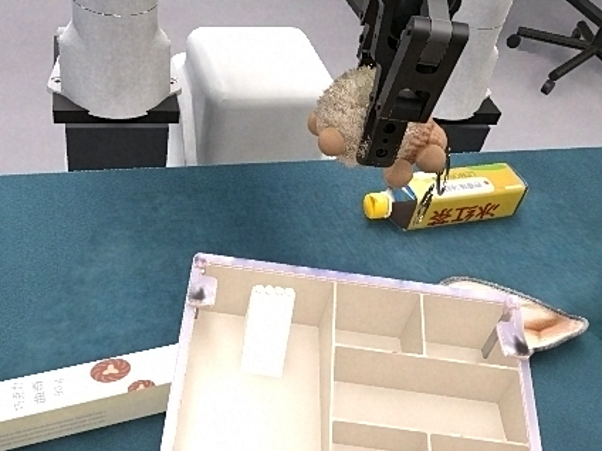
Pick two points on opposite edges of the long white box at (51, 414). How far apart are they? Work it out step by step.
Physical span ≈ 5.8 cm
Opposite edges: (43, 373), (57, 438)
Apparent span = sqrt((57 - 43)^2 + (438 - 373)^2) = 66 px
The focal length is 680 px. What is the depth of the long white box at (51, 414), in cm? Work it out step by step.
Depth = focal length * physical span / apparent span = 680 * 5.8 / 66 = 59.8 cm
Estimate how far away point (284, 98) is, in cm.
102.1
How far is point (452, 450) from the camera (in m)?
0.395
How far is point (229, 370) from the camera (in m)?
0.427
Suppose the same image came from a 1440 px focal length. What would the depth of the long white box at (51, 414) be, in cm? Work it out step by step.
Depth = focal length * physical span / apparent span = 1440 * 5.8 / 66 = 126.5 cm
